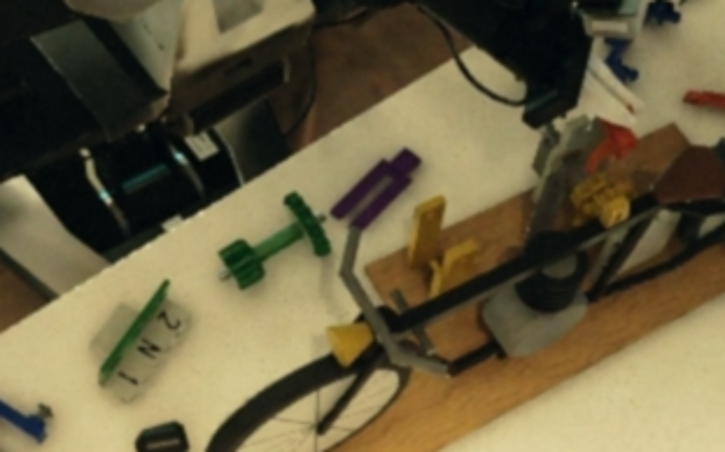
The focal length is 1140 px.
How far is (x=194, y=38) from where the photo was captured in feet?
3.787

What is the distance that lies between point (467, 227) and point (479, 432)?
0.664 feet

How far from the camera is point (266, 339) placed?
1.038 m

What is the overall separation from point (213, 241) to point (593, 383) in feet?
1.234

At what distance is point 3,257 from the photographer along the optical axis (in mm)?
1763

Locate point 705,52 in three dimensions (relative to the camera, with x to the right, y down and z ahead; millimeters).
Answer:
(380, -194, 1233)

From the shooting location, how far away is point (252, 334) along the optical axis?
1.039 meters

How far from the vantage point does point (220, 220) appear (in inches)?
43.14

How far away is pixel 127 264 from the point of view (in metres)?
1.068

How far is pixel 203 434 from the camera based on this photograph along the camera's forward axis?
991 millimetres

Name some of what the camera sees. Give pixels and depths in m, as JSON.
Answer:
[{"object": "model two-wheeler", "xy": [427, 383], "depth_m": 1.009}, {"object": "gear shift gate", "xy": [129, 352], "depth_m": 1.011}]

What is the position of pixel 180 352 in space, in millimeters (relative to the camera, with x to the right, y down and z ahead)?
(-158, 112, 1027)

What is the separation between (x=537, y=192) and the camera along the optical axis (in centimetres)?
109.3
